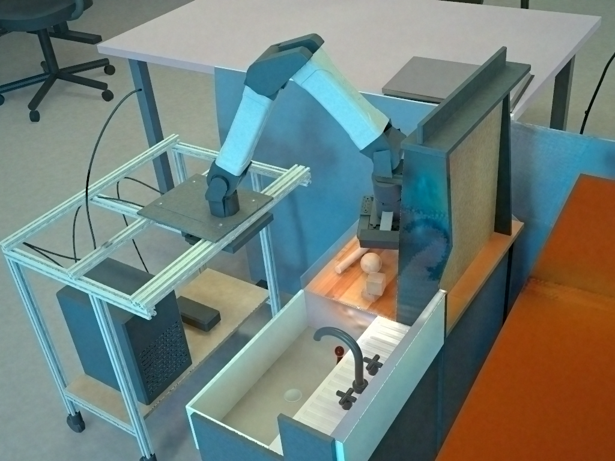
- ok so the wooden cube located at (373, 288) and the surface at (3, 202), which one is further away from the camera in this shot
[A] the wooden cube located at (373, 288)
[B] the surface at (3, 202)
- B
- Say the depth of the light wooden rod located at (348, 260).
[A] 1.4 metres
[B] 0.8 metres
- A
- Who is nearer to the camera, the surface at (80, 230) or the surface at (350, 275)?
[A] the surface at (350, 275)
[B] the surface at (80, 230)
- A
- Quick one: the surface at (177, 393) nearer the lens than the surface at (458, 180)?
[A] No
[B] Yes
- A
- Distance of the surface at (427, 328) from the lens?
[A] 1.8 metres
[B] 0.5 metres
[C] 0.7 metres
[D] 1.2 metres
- D
